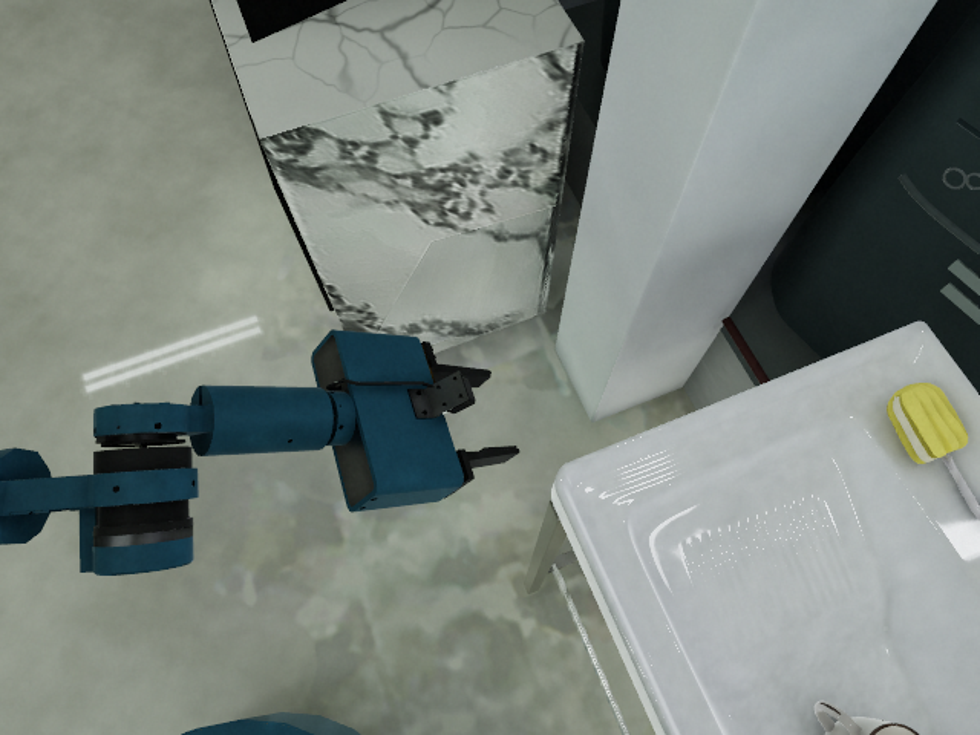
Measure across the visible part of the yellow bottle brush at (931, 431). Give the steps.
Physical size ~ 14.3 cm
Opposite edges: (908, 385), (971, 511)
Apparent size = sqrt((971 - 908)**2 + (511 - 385)**2) = 141 px
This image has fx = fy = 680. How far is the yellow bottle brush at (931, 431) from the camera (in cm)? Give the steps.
Depth = focal length * physical size / apparent size = 680 * 14.3 / 141 = 69.0 cm
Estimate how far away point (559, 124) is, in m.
1.101
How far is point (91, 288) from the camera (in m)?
1.729
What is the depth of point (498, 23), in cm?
98.1
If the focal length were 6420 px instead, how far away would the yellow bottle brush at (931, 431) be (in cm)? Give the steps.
Depth = focal length * physical size / apparent size = 6420 * 14.3 / 141 = 651.1 cm
